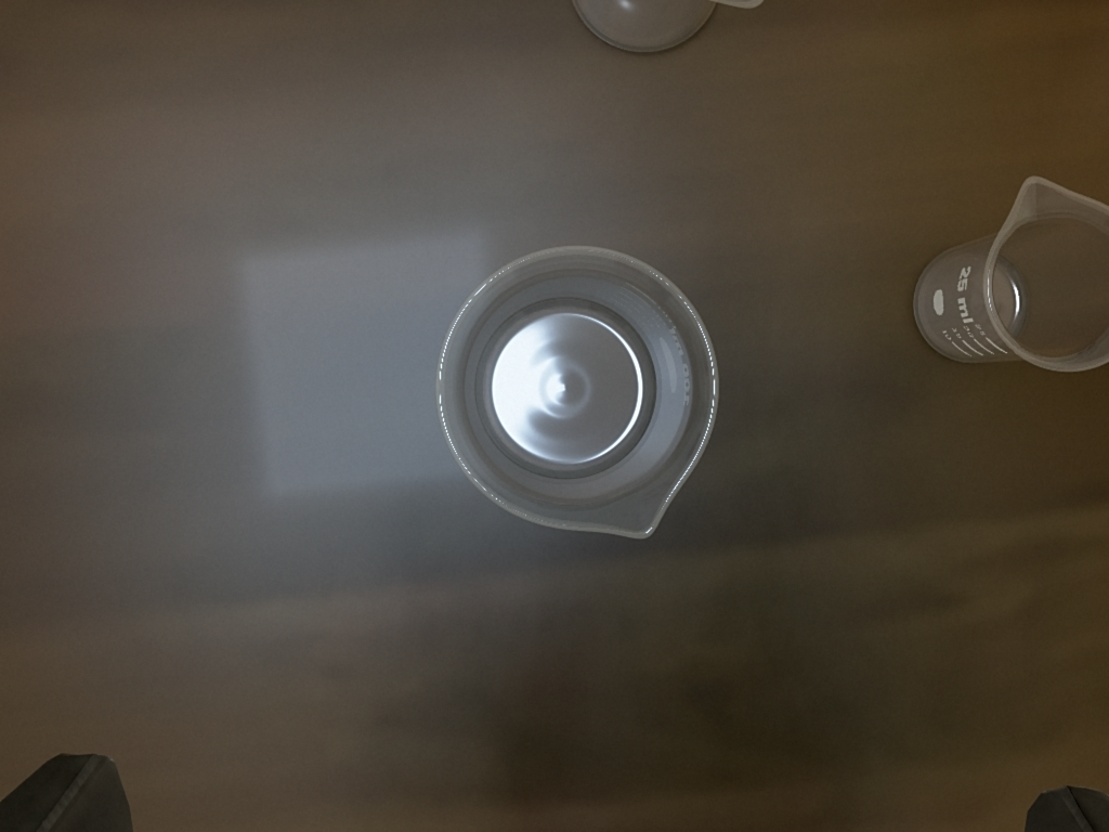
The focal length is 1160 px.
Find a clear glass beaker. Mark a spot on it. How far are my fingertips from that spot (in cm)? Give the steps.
Where the fingertips would meet: pixel (574, 811), depth ~ 10.1 cm
Clear glass beaker: pixel (586, 392), depth ~ 31.2 cm
Forward = object depth - fingertip depth = 31.2 - 10.1 = 21.1 cm
Right of the fingertips ~ 0.7 cm
Down from the fingertips ~ -4.1 cm
Total distance = sqrt(forward**2 + right**2 + down**2) = sqrt(21.1**2 + 0.7**2 + (-4.1)**2) = 21.5 cm
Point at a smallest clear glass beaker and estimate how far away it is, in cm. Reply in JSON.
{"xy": [1021, 276], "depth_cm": 31.3}
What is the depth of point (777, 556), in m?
0.317
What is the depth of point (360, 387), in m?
0.313
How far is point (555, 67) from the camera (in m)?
0.312
